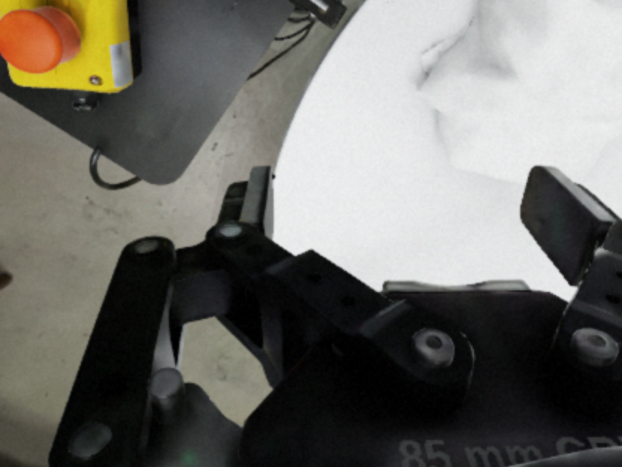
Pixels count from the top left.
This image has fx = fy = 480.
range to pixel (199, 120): 0.399 m
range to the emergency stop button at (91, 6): 0.301 m
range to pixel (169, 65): 0.377 m
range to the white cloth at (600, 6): 0.352 m
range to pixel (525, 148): 0.436 m
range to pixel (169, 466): 0.075 m
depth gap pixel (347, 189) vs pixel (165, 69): 0.138 m
